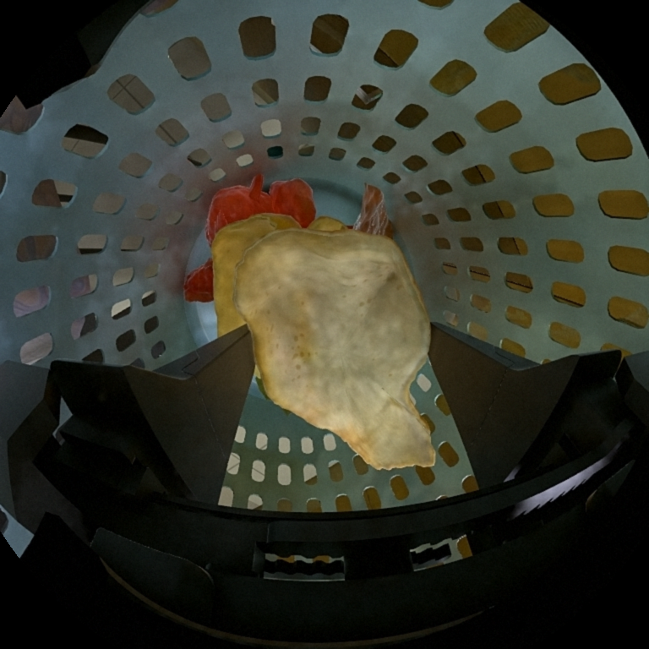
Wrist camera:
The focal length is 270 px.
- Which is more close to camera, the spot at pixel (x=91, y=349) or the light blue basket at (x=100, y=170)?
- the light blue basket at (x=100, y=170)
- Which is more close to camera, the spot at pixel (x=442, y=253) or the spot at pixel (x=372, y=423)?
- the spot at pixel (x=372, y=423)
- Which is more close to camera, the spot at pixel (x=324, y=114) or the spot at pixel (x=117, y=344)?
- the spot at pixel (x=324, y=114)
- Which is more close to camera, the fruit peel at (x=308, y=319) or the spot at pixel (x=203, y=406)?
- the spot at pixel (x=203, y=406)
- Could you estimate how far the spot at pixel (x=455, y=493) is from the camera?
- 121 mm
- Measure the straight-line distance from the fruit peel at (x=308, y=319) to the light blue basket at (x=100, y=170).
- 102 mm
